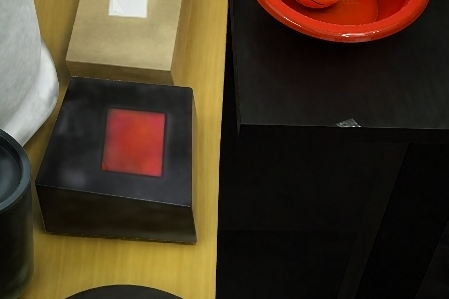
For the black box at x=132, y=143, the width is 119 millimetres.
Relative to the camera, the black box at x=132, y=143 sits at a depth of 931 millimetres.
